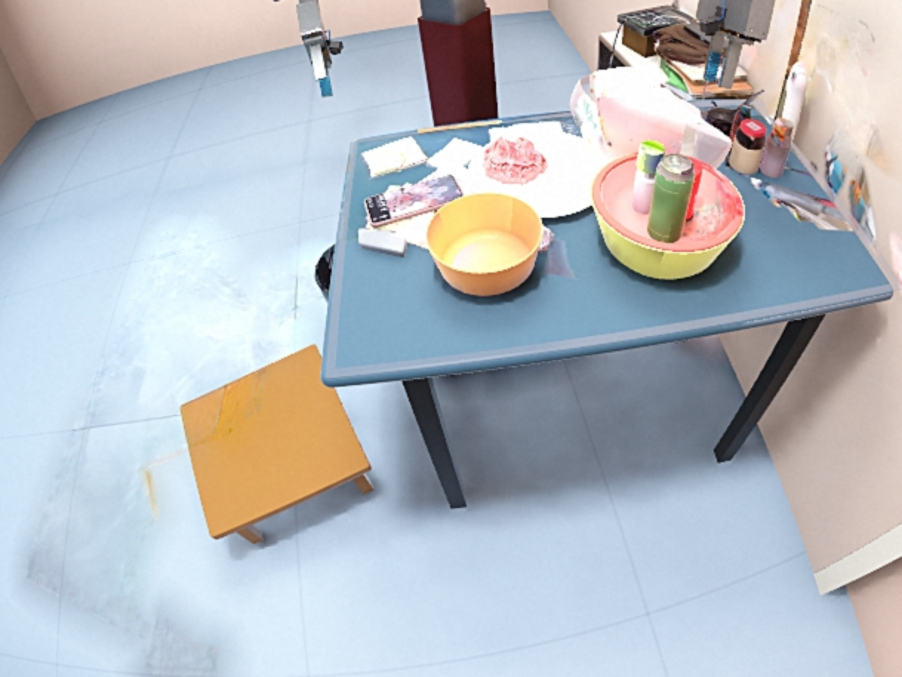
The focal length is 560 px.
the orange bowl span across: 0.166 m
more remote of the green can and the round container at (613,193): the round container
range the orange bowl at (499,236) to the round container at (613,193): 0.191 m
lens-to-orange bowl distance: 0.872 m
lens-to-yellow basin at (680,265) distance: 0.738 m
